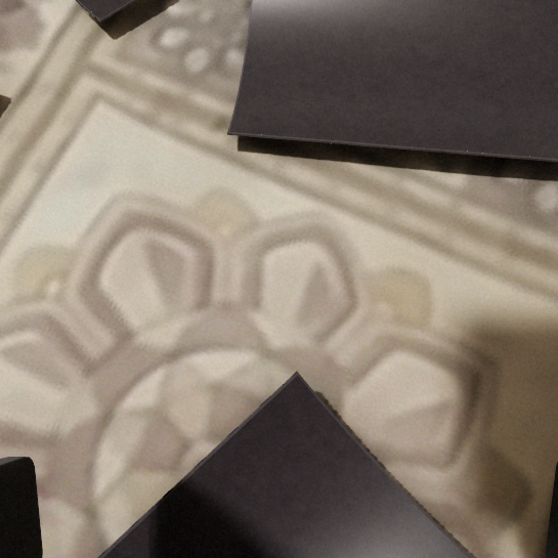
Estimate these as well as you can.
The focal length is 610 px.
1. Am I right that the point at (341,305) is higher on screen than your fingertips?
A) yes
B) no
A
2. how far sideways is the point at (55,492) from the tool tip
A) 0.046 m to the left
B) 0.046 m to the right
A
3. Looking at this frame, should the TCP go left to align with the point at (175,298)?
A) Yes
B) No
A
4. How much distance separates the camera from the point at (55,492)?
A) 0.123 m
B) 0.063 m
A
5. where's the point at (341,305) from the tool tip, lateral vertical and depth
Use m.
0.015 m to the right; 0.006 m up; 0.071 m forward
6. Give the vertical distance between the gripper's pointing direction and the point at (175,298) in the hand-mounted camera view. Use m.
0.008 m up
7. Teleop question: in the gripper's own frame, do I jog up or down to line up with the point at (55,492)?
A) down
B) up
A
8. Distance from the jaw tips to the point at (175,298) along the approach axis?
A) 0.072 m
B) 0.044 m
A
